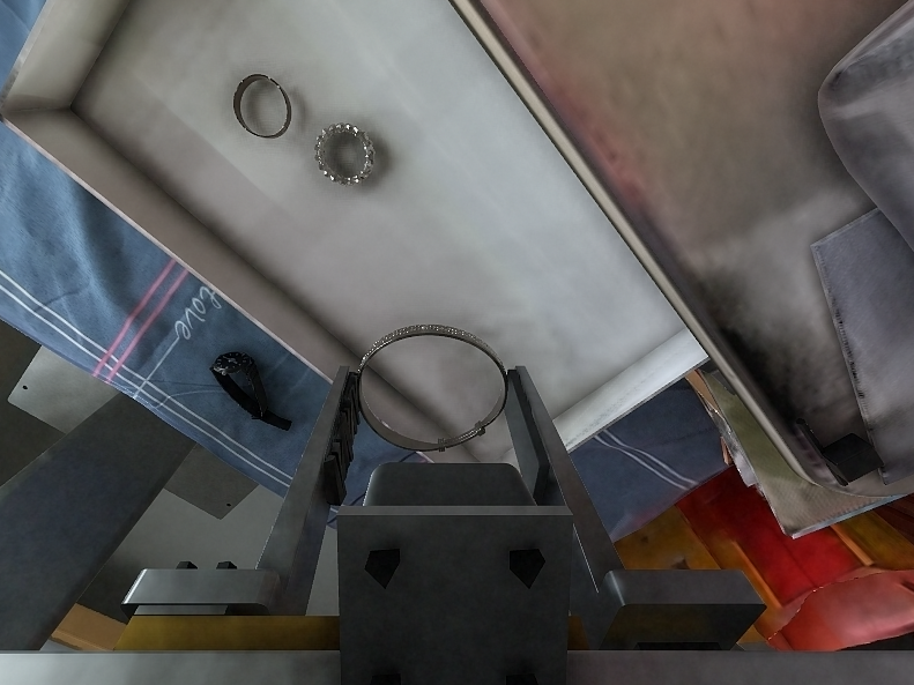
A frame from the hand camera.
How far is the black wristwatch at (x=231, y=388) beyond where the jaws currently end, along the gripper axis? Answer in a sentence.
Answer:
The remaining forward travel before the fingers are even with the black wristwatch at (x=231, y=388) is 8.4in.
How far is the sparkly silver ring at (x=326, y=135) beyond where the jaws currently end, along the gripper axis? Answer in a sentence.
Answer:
The remaining forward travel before the fingers are even with the sparkly silver ring at (x=326, y=135) is 1.5in.
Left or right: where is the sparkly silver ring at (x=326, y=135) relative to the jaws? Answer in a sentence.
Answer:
Relative to the gripper, the sparkly silver ring at (x=326, y=135) is on the left.
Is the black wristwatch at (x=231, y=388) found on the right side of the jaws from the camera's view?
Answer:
no
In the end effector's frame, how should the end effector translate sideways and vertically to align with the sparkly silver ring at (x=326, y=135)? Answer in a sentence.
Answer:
To center the sparkly silver ring at (x=326, y=135) on the tool axis, the gripper moves 1.5in left and 3.4in up.
